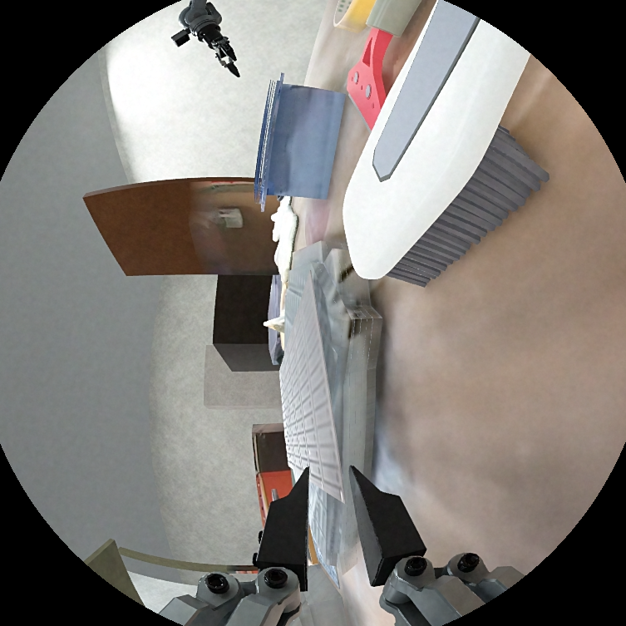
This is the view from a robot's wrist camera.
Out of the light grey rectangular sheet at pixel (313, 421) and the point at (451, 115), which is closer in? It's the point at (451, 115).
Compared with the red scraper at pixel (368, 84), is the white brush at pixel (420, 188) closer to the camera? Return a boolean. True
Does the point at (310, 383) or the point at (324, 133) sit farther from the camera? The point at (324, 133).
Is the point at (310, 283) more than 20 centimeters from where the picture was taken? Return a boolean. False
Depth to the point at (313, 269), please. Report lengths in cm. 15.0 centimeters, roughly.
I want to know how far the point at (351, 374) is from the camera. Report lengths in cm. I'd estimate 12.0 centimeters.
